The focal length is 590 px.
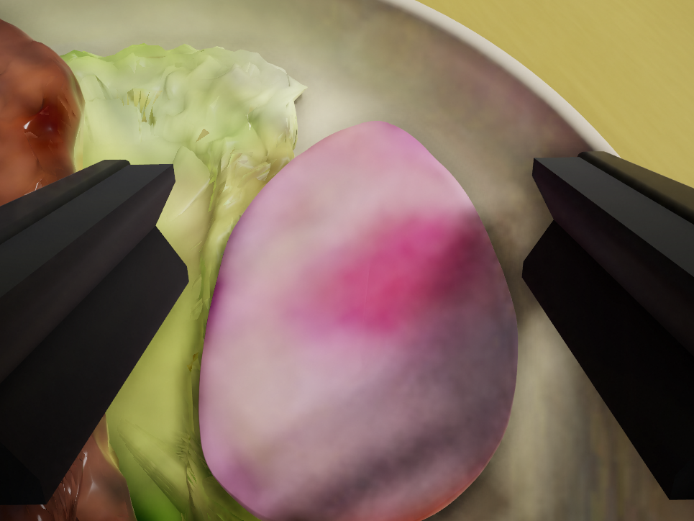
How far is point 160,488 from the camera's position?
0.10 meters

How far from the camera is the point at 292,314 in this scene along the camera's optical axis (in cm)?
10.4

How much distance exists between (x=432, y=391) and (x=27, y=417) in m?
0.06

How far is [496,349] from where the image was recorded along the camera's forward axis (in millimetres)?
101

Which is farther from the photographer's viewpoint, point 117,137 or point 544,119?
point 117,137

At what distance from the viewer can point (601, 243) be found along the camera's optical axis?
7.3 centimetres

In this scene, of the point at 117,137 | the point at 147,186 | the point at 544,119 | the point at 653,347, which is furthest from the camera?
the point at 117,137

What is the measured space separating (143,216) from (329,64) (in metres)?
0.07

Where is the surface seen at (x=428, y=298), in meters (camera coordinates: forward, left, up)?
(0.105, -0.015, -0.007)

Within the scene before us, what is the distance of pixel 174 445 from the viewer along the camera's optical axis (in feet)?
0.35

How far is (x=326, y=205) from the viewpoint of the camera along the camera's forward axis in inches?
4.50

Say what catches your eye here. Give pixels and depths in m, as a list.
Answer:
- pink food slice (329, 406): 0.097 m

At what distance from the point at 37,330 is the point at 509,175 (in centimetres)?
9.2

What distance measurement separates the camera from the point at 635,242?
0.203 feet

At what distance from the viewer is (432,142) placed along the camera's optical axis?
13.1 cm

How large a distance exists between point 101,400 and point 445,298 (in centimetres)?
5.9

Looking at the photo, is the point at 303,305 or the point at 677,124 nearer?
the point at 303,305

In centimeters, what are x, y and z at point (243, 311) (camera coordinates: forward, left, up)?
(10.5, 1.9, -0.9)
